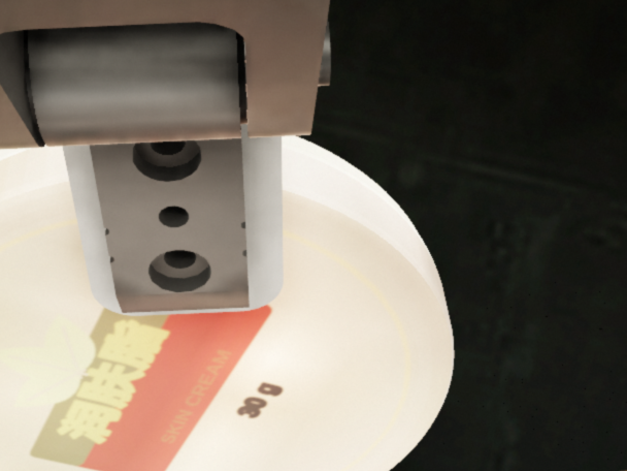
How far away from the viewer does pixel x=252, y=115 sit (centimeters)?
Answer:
7.4 cm
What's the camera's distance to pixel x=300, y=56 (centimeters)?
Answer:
6.5 cm
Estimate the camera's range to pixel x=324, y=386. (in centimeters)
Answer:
15.2 cm
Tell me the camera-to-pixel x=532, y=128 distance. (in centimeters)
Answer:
32.1 cm
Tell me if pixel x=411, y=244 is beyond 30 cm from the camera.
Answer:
no
